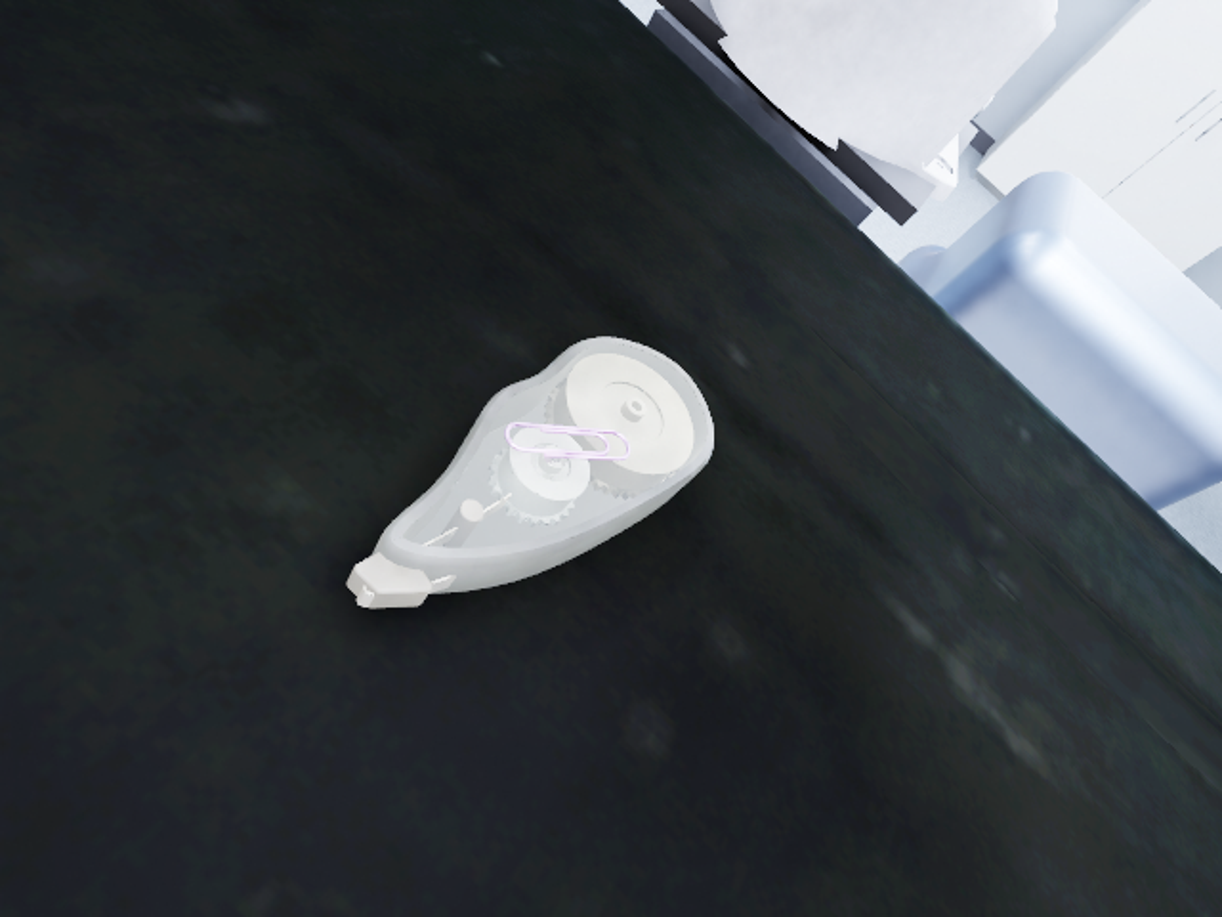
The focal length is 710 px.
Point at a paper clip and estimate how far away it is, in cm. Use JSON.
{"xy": [547, 430], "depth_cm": 13.8}
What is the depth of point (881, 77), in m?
0.32
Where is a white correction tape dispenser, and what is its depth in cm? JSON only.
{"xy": [522, 524], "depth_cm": 12.5}
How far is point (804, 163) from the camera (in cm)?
33.7
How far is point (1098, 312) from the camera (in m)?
0.42
